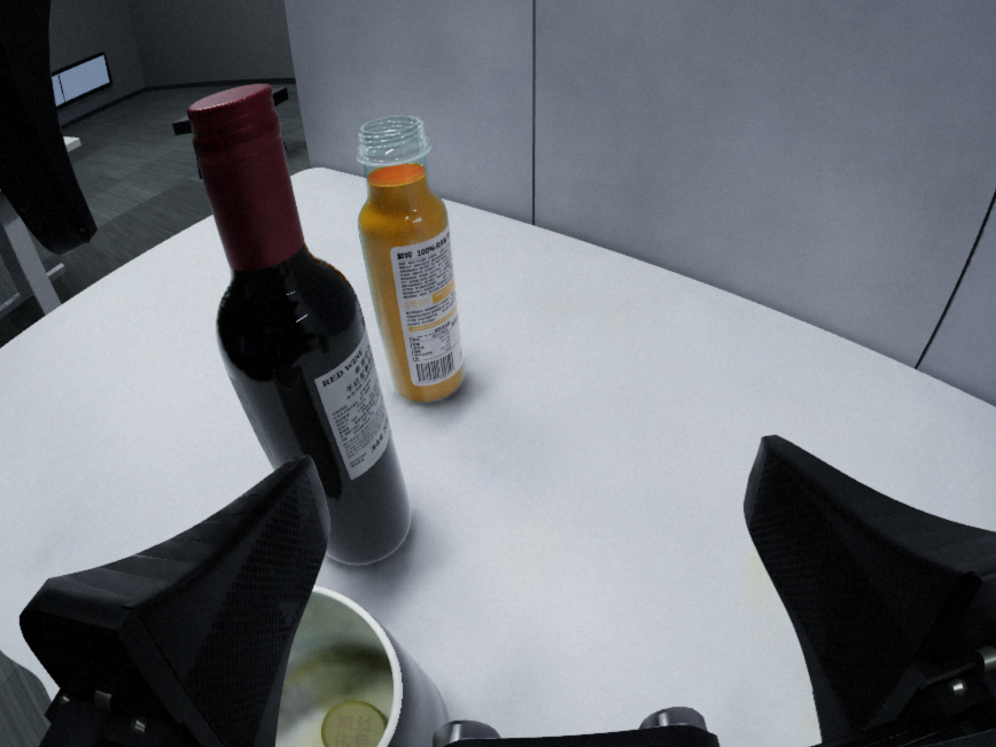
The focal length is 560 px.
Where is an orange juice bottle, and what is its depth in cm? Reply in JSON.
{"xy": [428, 368], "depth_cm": 35.5}
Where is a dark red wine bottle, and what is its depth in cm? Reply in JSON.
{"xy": [324, 387], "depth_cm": 19.8}
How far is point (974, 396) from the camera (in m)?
0.37
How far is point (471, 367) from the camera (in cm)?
40.4
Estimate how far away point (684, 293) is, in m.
0.47
